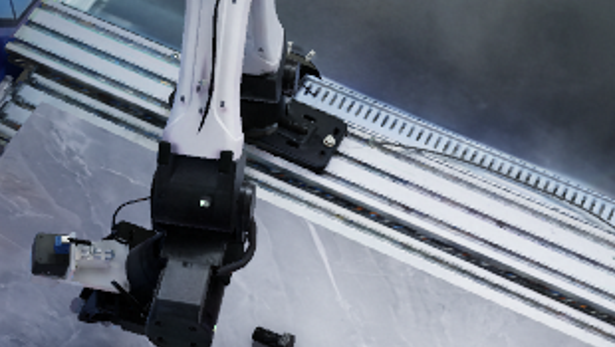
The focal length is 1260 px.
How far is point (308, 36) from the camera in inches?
59.29

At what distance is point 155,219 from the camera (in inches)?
42.04

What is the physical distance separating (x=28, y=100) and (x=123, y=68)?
116 millimetres

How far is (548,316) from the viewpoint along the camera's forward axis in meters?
1.324

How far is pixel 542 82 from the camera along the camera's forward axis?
147.4 cm

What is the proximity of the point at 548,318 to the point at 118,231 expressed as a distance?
0.465 m

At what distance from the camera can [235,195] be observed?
1058 millimetres

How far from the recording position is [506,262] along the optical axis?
1.344m

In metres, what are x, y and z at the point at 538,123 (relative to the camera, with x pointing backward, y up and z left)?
(-1.442, 0.057, -0.265)

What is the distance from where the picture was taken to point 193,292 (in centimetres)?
104.9

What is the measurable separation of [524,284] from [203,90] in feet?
1.609

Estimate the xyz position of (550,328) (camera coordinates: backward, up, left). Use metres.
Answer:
(-1.298, -0.160, -0.252)

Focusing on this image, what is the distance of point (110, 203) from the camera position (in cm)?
137.3

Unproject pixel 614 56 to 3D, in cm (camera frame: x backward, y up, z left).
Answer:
(-149.6, 13.9, -36.4)

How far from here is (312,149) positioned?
1.404 metres
